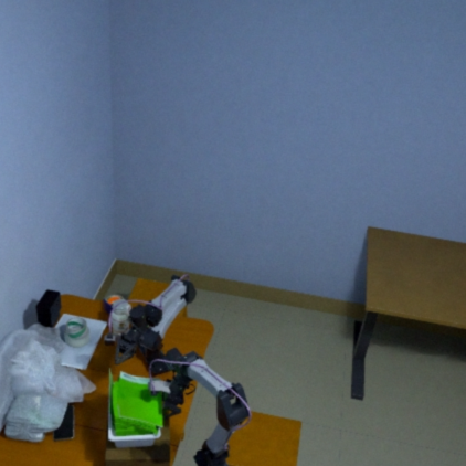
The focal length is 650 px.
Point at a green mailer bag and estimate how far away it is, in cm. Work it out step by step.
Position in the image: (129, 396)
Edges: (117, 393), (162, 404)
Apparent span = sqrt((162 - 117)**2 + (404 - 393)**2) = 46 px
True span ~ 16.9 cm
Distance from the camera = focal length * true span / apparent span = 650 * 16.9 / 46 = 238.8 cm
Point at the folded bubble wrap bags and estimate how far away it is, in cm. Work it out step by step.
Position in the image: (21, 425)
Edges: (10, 409), (59, 426)
Apparent span = sqrt((59 - 10)**2 + (426 - 409)**2) = 52 px
True span ~ 19.5 cm
Distance from the camera = focal length * true span / apparent span = 650 * 19.5 / 52 = 243.8 cm
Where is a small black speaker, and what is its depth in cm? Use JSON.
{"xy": [48, 307], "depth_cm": 285.1}
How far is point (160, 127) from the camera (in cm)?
376.5
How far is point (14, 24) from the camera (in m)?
2.437
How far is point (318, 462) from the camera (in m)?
3.381
